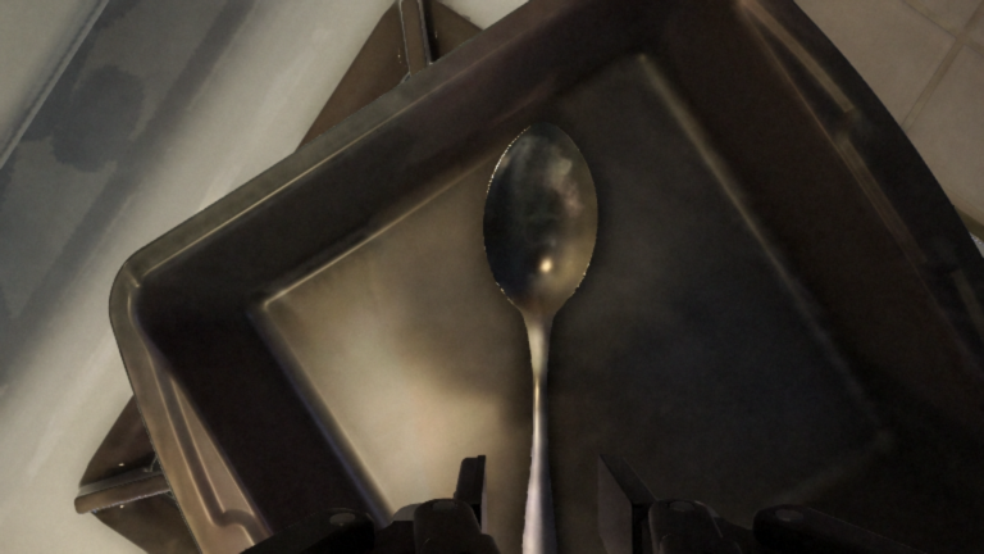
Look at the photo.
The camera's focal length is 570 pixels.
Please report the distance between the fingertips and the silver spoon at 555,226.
About 0.091 metres

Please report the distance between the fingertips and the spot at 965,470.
About 0.144 metres

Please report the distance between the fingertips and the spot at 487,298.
About 0.078 metres

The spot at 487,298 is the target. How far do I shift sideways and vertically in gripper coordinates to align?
Left 0.015 metres, up 0.053 metres

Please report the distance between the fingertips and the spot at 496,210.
About 0.093 metres

